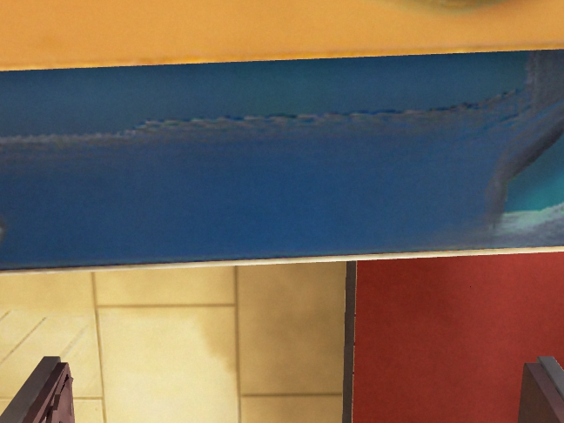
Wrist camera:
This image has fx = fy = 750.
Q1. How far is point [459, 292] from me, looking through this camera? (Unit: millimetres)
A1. about 850 mm

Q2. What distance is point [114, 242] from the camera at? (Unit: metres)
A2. about 0.124 m

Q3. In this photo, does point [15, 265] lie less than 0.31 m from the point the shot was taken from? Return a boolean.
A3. true

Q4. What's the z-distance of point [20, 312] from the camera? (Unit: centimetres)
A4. about 114.2 cm

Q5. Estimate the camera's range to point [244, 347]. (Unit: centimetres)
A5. about 115.9 cm

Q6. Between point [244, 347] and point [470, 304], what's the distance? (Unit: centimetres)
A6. about 42.3 cm

